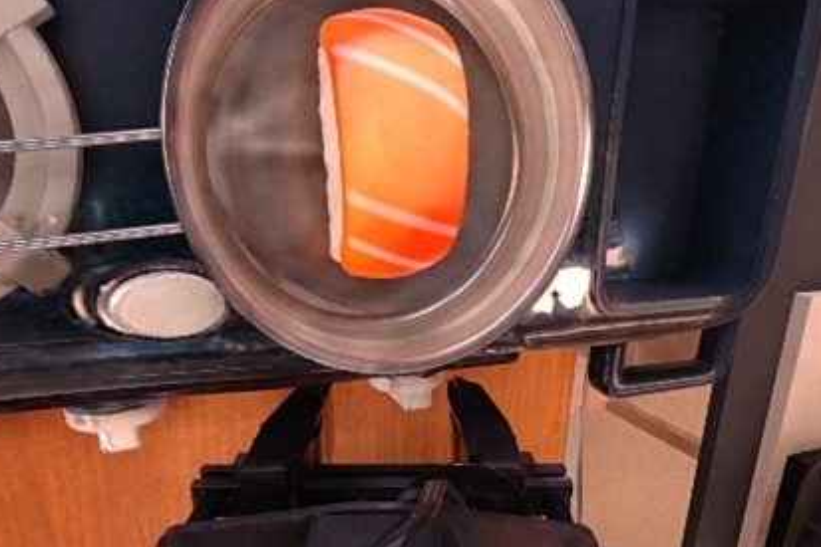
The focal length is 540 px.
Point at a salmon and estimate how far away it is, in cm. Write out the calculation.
Pixel: (414, 90)
Opposite edges: (390, 9), (401, 276)
Apparent size = sqrt((401 - 390)**2 + (276 - 9)**2) = 267 px
Physical size ~ 5.6 cm
Distance from the camera = focal length * physical size / apparent size = 540 * 5.6 / 267 = 11.3 cm
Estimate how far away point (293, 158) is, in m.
0.131
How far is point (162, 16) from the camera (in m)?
0.121
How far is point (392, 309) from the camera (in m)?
0.151
